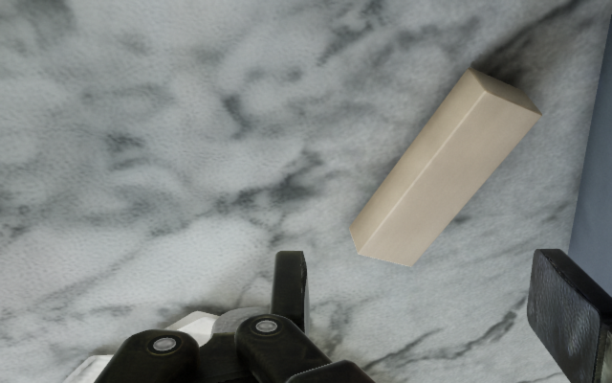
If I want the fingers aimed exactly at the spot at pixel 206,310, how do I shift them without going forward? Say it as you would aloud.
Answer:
Three inches to the left, two inches down.
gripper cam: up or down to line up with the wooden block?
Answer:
Up.
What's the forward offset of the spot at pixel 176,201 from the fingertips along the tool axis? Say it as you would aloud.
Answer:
Two inches.
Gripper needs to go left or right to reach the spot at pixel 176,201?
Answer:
Left.
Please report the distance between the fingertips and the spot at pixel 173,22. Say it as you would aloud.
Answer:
Four inches.
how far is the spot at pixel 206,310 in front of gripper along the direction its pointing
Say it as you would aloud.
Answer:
Three inches.
